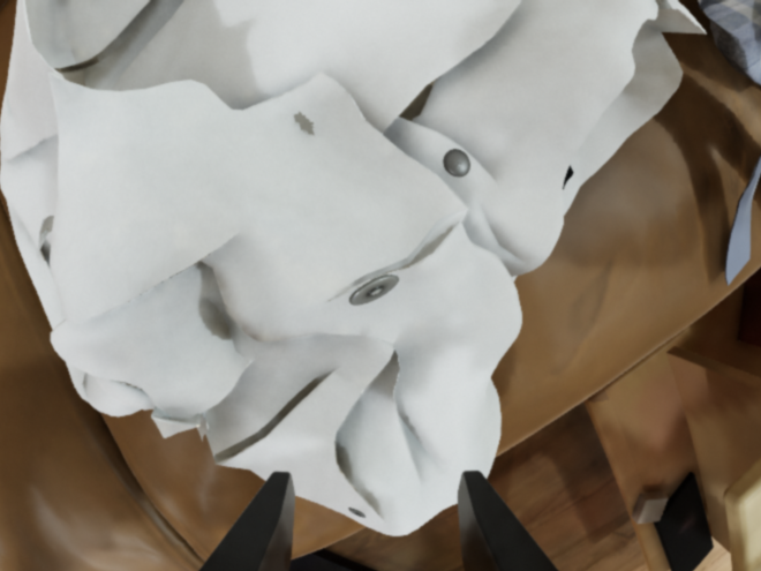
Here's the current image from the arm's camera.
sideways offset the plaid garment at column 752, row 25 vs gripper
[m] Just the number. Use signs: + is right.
0.213
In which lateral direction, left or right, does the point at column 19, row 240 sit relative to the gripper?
left
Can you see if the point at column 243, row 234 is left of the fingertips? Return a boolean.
true
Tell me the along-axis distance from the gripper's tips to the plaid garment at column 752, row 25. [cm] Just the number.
14.6
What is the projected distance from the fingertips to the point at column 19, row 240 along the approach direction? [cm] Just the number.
11.2
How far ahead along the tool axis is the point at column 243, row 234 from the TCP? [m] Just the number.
0.031
